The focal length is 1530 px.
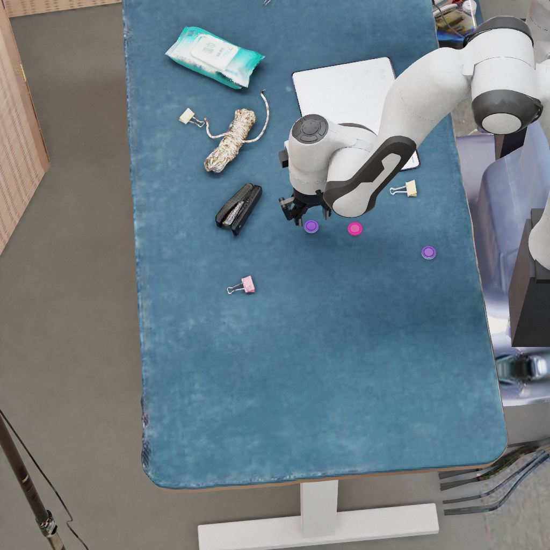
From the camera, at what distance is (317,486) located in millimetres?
3366

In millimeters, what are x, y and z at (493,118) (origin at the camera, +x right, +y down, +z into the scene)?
(374, -267, 2615)

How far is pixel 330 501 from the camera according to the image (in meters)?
3.457

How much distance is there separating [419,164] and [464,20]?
1.062m

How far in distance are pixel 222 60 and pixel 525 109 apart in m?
0.963

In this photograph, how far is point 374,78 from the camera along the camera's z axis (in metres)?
3.413

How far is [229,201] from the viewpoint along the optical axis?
324.8cm

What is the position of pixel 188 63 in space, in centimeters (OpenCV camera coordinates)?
(-19.2, -47.1, 340.7)

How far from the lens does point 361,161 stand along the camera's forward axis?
2903mm

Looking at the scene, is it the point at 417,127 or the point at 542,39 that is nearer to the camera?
the point at 417,127

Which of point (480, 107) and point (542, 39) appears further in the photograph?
point (542, 39)

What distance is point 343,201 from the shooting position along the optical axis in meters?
2.885

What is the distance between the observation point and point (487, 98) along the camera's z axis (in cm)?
260.9

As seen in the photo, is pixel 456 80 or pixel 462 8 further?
pixel 462 8

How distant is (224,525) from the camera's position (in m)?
3.692

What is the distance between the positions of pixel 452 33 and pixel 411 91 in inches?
62.76

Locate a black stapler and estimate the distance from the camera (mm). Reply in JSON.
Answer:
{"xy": [242, 203], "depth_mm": 3244}

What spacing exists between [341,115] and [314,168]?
44.6 cm
